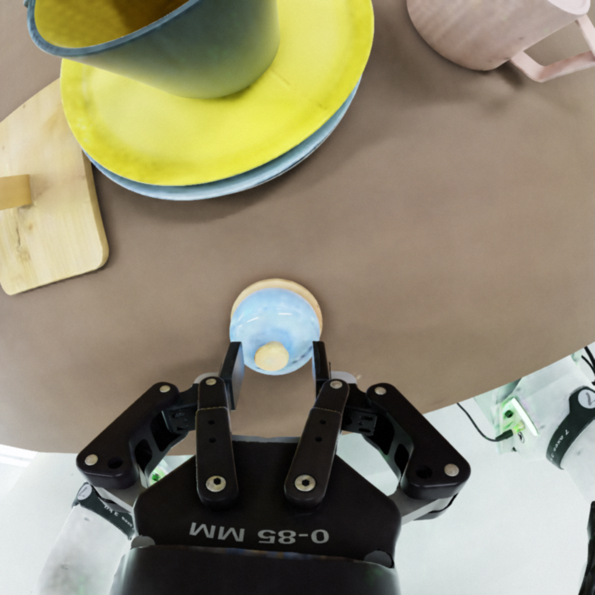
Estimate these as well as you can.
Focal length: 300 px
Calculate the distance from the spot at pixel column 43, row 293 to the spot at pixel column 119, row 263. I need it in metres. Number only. 0.104
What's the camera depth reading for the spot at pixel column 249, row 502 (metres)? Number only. 0.074
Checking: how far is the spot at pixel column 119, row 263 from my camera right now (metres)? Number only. 0.198
